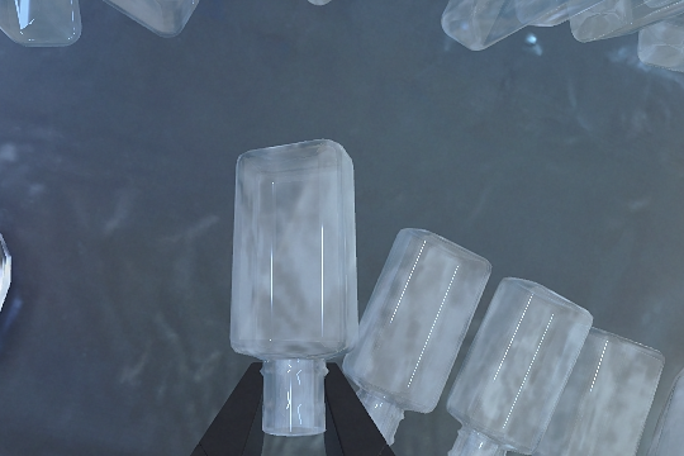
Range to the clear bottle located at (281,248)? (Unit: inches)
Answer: 5.2
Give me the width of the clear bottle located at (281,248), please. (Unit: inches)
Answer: 1.4
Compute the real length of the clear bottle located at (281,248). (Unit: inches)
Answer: 3.1
